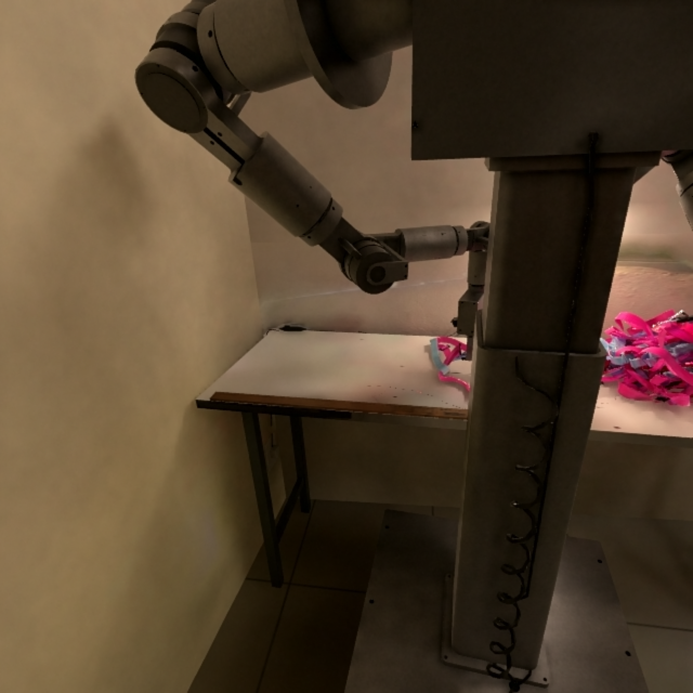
how far is it the spot at pixel (435, 188) to the spot at pixel (471, 487)
(in centimetres) A rough figure will do. Tell me briefly.
It's about 86 cm.

What's the depth to the wooden ruler at (434, 412) (centimetres)? A rough figure will do. Tell me briefly.
The wooden ruler at (434, 412) sits about 97 cm away.

Compare the depth of the spot at pixel (435, 188) and the spot at pixel (128, 190). Which is farther? Tell me briefly.
the spot at pixel (435, 188)

The wooden ruler at (434, 412) to the spot at pixel (183, 530), how far (centimetres)? A rough figure will do. Tell me briefly.
Straight line: 69 cm.

Is the distance from the camera to the spot at pixel (95, 487) greater than the distance to the spot at pixel (471, 487)?
yes

Which sits in front relative to the camera, the spot at pixel (105, 312) or the spot at pixel (626, 377)? Tell me briefly.
It looks like the spot at pixel (105, 312) is nearer.

Tell me the distance from the viewpoint to the spot at pixel (183, 530). (in centimetres) A rough figure will do. Tell me briefly.
Its depth is about 110 cm.

Could you work out the distance between the spot at pixel (128, 190) and the spot at pixel (105, 312) (centimetres)? A rough figure will do. Tell me briefly.
Approximately 24 cm.

